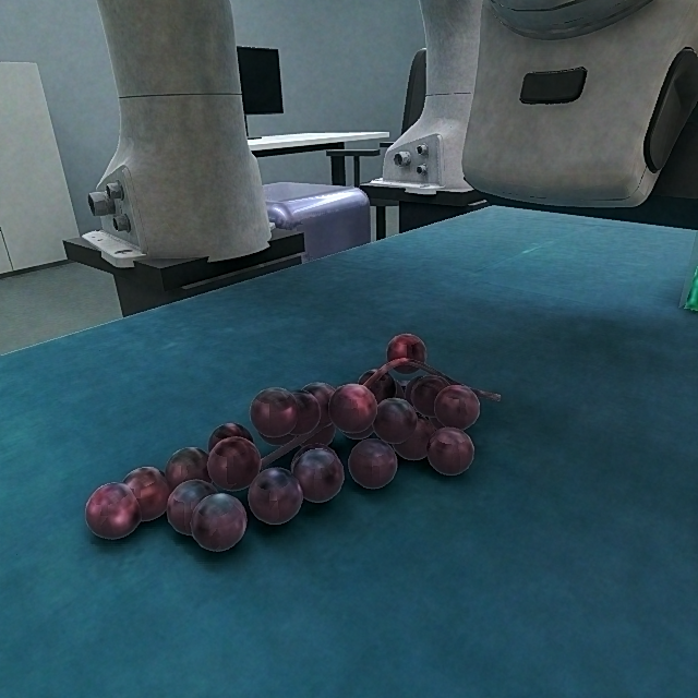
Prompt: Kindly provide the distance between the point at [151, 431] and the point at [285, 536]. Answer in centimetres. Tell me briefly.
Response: ~10.0 cm

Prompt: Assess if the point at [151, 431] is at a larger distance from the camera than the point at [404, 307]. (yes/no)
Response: no

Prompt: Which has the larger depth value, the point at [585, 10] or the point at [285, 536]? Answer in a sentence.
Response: The more distant is the point at [285, 536].

